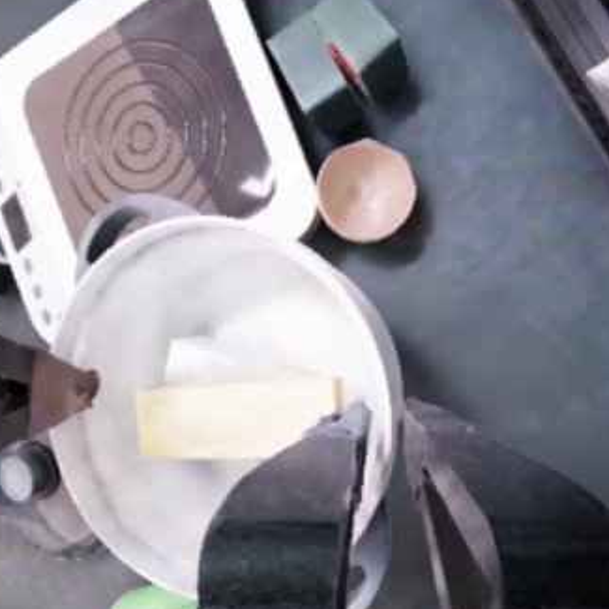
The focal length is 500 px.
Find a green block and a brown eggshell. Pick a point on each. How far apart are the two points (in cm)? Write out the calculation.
Green block: pixel (334, 113), depth ≈ 22.3 cm
Brown eggshell: pixel (368, 210), depth ≈ 24.1 cm
Gap across the image ≈ 4.2 cm
Depth gap = 24.1 - 22.3 = 1.8 cm
Distance = √(gap across the image² + depth gap²) = √(4.2² + 1.8²) = 4.6 cm
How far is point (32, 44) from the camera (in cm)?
25.2
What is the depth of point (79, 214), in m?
0.252
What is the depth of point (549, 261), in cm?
22.2
